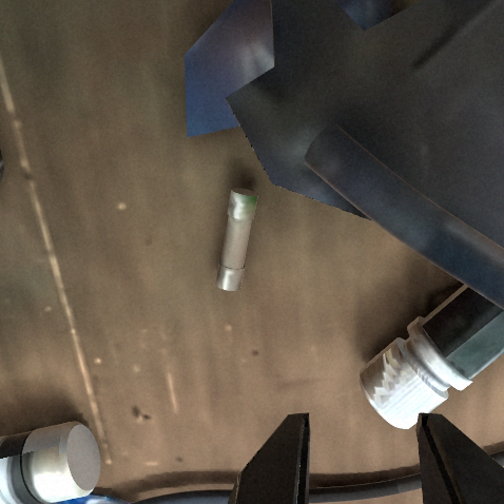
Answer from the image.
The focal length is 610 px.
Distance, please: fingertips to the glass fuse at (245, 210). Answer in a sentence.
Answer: Right now, the glass fuse at (245, 210) is 0.045 m from the gripper tips.
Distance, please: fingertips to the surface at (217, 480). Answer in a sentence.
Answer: From the fingertips, the distance to the surface at (217, 480) comes to 0.062 m.
